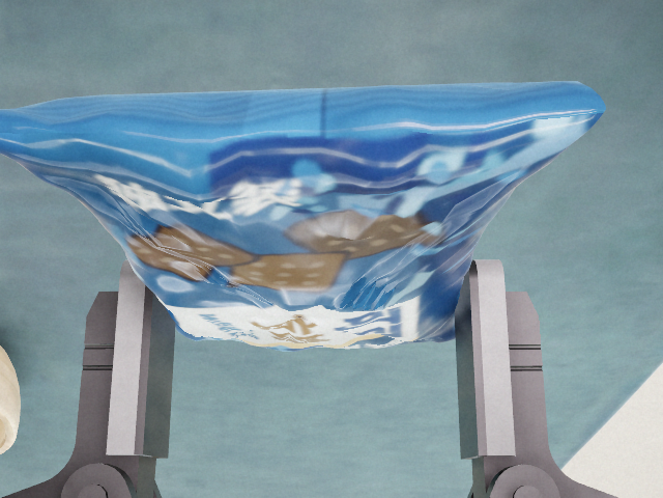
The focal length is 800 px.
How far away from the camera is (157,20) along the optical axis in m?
0.233

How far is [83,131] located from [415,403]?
0.368m

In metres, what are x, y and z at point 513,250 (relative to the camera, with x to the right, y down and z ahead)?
(0.073, 0.001, 0.320)

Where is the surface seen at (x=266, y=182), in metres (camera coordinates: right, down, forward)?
(-0.007, -0.007, 0.084)

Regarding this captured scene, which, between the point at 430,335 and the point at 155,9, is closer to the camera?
the point at 430,335

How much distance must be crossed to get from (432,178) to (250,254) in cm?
3.1

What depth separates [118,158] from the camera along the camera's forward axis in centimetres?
8.1

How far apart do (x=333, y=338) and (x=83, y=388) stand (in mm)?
49

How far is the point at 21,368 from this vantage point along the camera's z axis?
40.3 cm

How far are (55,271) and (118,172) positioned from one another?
269 millimetres

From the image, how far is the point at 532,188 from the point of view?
0.290 m

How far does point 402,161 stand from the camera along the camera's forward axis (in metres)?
0.079

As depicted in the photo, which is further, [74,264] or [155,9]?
[74,264]

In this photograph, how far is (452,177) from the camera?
0.082m

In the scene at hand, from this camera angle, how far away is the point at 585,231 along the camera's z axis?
1.018 feet

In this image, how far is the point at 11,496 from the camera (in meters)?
0.145

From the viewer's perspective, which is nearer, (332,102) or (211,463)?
(332,102)
